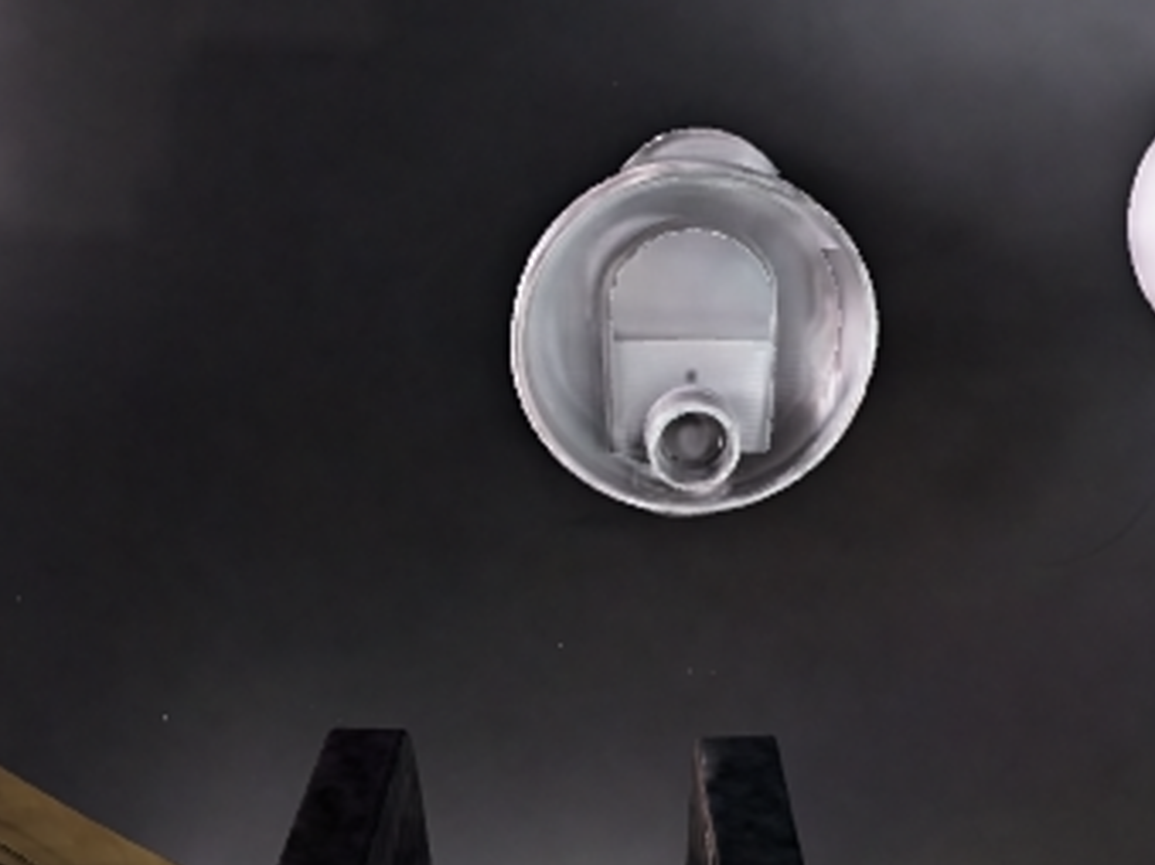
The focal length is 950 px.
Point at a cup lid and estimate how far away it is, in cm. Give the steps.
Position in the image: (747, 335)
Endpoints: (564, 462), (820, 206)
Apparent span = sqrt((820 - 564)^2 + (462 - 206)^2) = 362 px
Actual span ≈ 8.7 cm
Depth = focal length * actual span / apparent span = 950 * 8.7 / 362 = 22.8 cm
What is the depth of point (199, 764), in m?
0.304
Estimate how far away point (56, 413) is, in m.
0.247
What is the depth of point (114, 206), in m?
0.221
